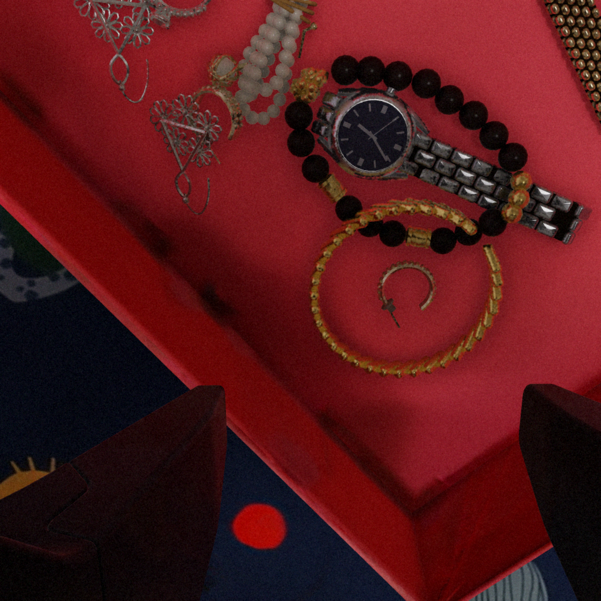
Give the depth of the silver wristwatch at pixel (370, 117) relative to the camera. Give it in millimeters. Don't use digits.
One hundred ninety-nine millimetres.

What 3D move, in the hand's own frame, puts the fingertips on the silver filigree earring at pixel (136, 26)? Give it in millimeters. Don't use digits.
Fifty-seven millimetres to the left, sixty-two millimetres up and one hundred thirteen millimetres forward.

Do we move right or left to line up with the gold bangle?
Right.

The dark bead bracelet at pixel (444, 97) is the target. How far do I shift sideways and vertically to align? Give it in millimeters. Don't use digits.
Twenty-eight millimetres to the right and forty-three millimetres up.

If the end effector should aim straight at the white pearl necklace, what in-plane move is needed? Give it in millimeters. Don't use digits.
Twenty-six millimetres to the left and forty-six millimetres up.

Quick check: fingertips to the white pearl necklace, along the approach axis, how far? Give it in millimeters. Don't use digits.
One hundred five millimetres.

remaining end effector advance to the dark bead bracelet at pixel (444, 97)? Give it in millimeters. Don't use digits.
One hundred six millimetres.

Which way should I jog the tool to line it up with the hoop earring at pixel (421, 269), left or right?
Right.

